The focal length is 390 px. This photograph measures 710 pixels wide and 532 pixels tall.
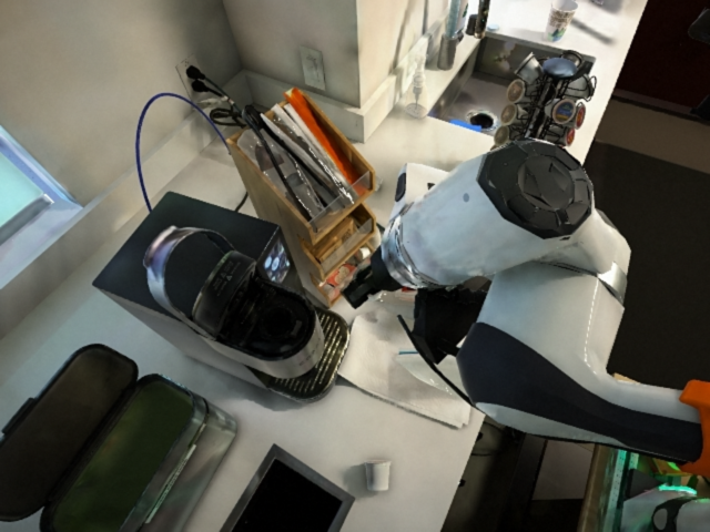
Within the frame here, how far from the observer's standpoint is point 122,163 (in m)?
1.019

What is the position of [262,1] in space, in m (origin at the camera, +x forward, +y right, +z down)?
(1.012, -0.239, -0.683)

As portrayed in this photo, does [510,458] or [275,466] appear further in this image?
[510,458]

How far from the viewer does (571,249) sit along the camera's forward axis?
261 millimetres

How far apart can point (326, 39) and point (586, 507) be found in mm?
1212

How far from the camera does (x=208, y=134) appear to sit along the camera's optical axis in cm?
120.3

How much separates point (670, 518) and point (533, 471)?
80.4cm

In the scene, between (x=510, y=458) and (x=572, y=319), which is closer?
(x=572, y=319)

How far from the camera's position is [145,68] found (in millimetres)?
967

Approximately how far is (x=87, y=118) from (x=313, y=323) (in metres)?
0.762

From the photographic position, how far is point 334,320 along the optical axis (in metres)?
0.852

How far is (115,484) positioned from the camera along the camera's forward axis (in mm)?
648

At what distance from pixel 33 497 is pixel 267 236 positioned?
47.6cm

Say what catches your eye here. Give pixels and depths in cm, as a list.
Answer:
- bagged utensil (305, 154): 68.2 cm
- clear pump bottle (418, 99): 118.2 cm

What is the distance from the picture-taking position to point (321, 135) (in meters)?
0.697

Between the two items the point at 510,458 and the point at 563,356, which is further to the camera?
the point at 510,458

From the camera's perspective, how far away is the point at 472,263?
28.6 centimetres

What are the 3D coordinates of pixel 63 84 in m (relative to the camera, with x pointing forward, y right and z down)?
(0.827, -0.615, -0.383)
